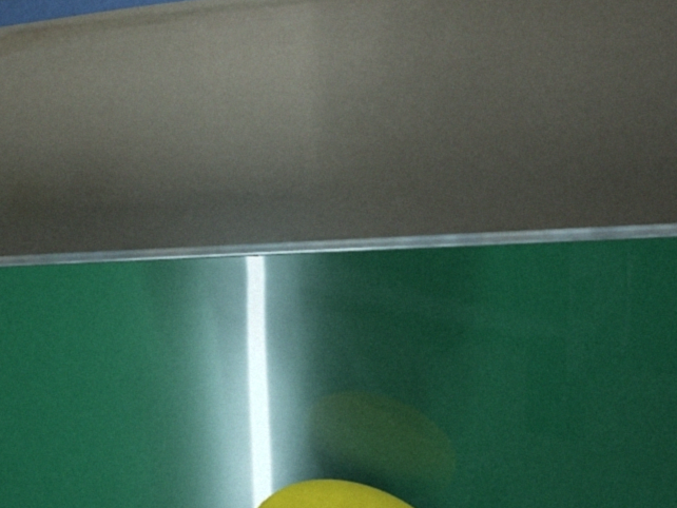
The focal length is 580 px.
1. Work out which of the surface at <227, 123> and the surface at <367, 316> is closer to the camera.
surface at <367, 316>
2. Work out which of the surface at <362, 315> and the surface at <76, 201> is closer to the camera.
surface at <362, 315>
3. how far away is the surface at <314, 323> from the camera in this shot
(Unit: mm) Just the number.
121
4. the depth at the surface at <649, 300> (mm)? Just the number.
109
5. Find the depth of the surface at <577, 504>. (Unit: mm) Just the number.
119
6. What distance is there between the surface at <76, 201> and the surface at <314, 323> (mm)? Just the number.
128
